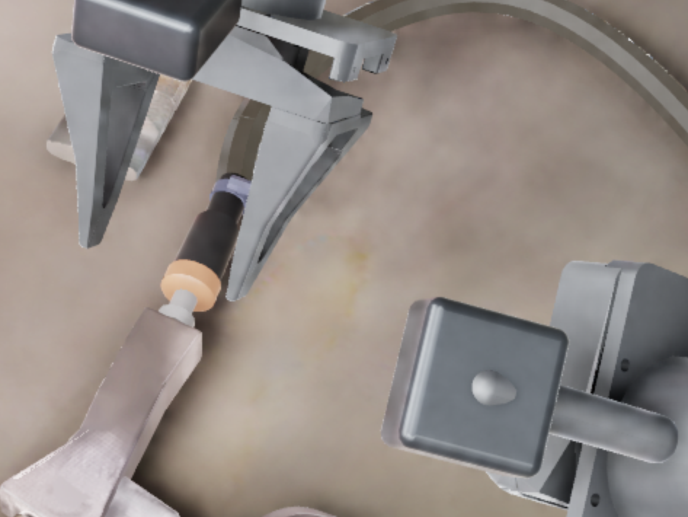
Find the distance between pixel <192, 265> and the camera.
approx. 95 centimetres
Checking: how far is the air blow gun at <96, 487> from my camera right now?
approx. 89 centimetres
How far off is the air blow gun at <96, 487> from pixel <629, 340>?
approx. 22 centimetres
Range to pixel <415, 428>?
approx. 70 centimetres
